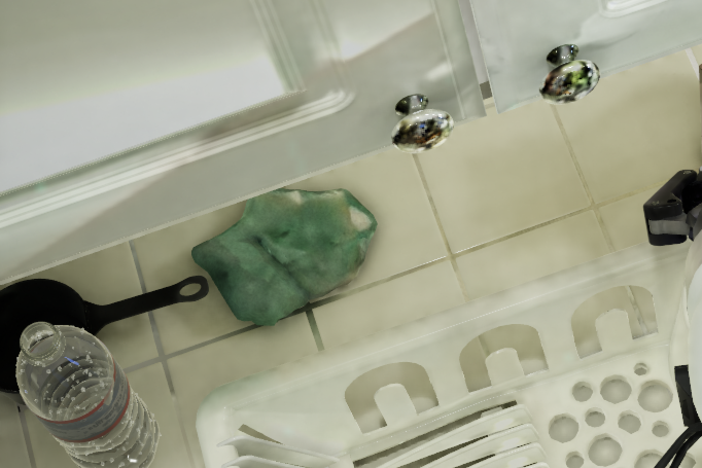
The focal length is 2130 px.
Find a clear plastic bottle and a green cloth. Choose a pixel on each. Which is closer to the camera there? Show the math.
Clear plastic bottle: pixel (76, 381), depth ≈ 135.3 cm
Green cloth: pixel (303, 265), depth ≈ 154.0 cm
Comparison: 135.3 < 154.0
Closer to the camera: clear plastic bottle
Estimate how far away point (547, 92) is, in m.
1.02
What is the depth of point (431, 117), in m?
1.01
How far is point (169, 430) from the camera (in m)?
1.51
